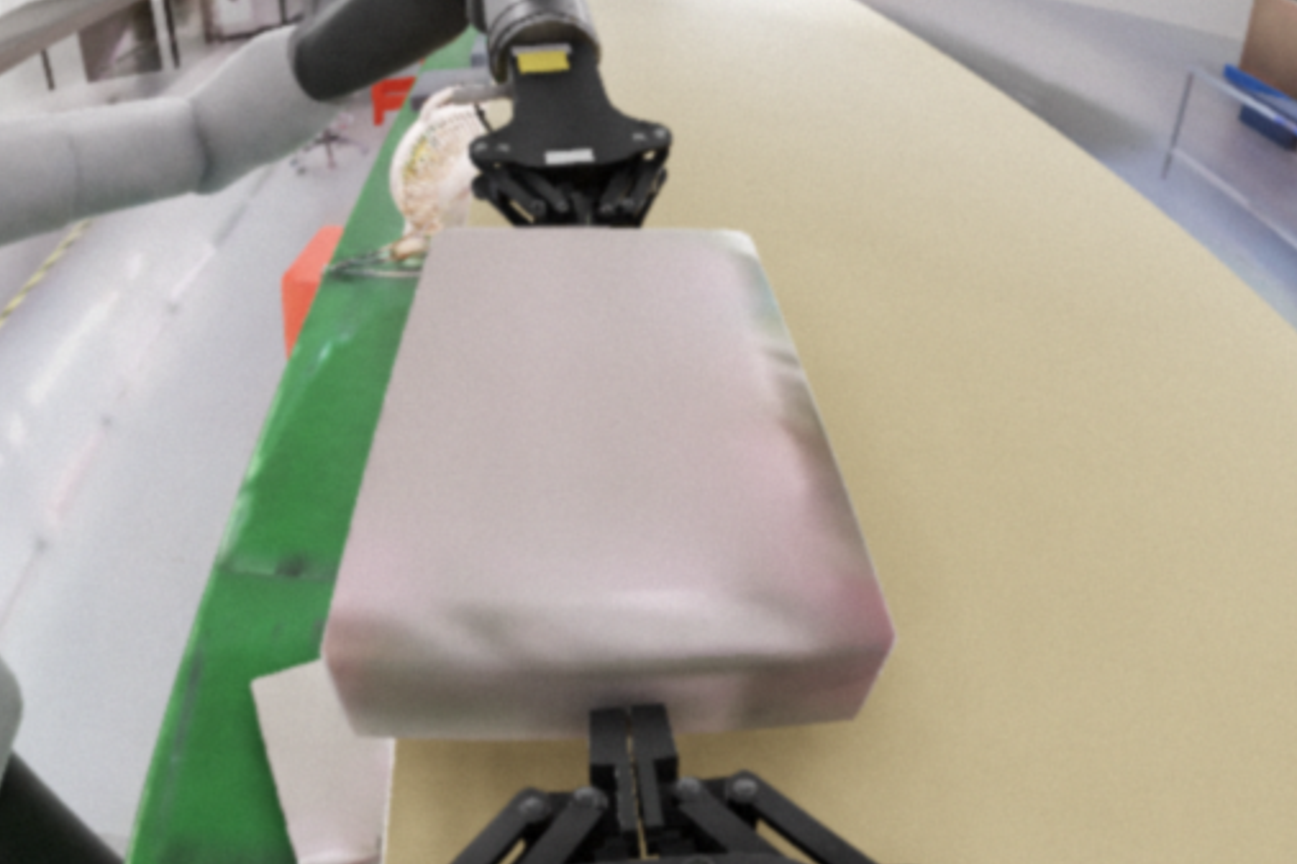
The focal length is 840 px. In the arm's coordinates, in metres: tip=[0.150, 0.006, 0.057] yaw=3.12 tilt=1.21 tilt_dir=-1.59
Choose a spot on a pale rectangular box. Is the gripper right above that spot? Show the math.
Pale rectangular box: pixel (565, 503)
Where the gripper would land: (624, 730)
Error right in the picture ~ -0.012 m
Error up in the picture ~ 0.044 m
Picture right, in the arm's axes = (cos(yaw), sin(yaw)) = (cos(3.12), sin(3.12)) = (-1.000, 0.022)
Picture up, in the arm's axes = (-sin(yaw), cos(yaw)) = (-0.022, -1.000)
Move = error right * picture right + error up * picture up = -0.012 * (-1.000, 0.022) + 0.044 * (-0.022, -1.000) = (0.011, -0.044) m
Target = tip + move = (0.150, 0.006) + (0.011, -0.044) = (0.161, -0.038) m
Length of the move = sqrt(0.011**2 + (-0.044)**2) = 0.045 m
Lined up (within 0.02 m)? 0.045 >= 0.02, so no
